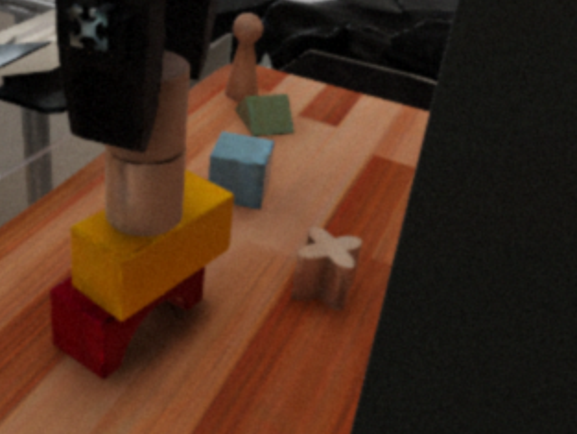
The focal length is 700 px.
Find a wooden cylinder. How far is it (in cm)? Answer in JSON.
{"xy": [152, 204], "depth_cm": 24.5}
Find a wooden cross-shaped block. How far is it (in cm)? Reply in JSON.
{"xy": [338, 257], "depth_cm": 30.8}
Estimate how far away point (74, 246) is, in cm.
25.5
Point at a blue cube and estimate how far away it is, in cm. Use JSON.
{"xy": [236, 154], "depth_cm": 37.0}
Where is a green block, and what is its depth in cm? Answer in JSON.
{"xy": [253, 111], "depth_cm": 45.3}
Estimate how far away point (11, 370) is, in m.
0.27
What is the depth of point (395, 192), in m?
0.41
